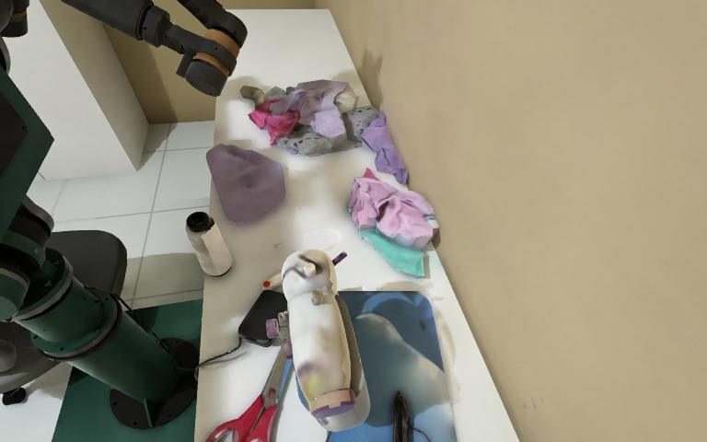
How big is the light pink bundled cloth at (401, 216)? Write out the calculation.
Actual size ≈ 20.4 cm
Edge pixels: (349, 199), (438, 228)
Size in the image = √((438 − 349)² + (228 − 199)²) = 94 px
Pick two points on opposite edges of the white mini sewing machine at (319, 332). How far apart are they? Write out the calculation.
Actual size ≈ 21.5 cm
Edge pixels: (306, 249), (335, 431)
Size in the image = √((335 − 306)² + (431 − 249)²) = 184 px
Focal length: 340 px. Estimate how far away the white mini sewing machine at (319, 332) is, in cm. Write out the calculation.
Distance = focal length × actual size / size in the image = 340 × 21.5 / 184 = 39.7 cm
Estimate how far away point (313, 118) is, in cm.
85.5
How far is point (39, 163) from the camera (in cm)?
50.0
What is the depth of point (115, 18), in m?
0.566
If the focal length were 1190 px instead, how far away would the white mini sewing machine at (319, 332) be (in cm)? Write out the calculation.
Distance = focal length × actual size / size in the image = 1190 × 21.5 / 184 = 139.0 cm
